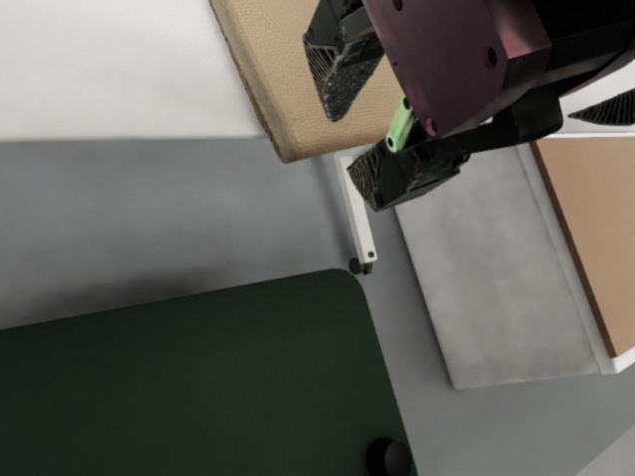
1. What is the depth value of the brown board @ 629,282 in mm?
About 1163 mm
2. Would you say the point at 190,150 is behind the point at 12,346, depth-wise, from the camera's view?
Yes
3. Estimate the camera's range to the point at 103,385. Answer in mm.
About 650 mm
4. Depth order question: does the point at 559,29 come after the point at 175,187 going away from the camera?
No
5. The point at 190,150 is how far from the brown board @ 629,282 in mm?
About 1009 mm
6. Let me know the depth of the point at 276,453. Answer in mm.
About 748 mm
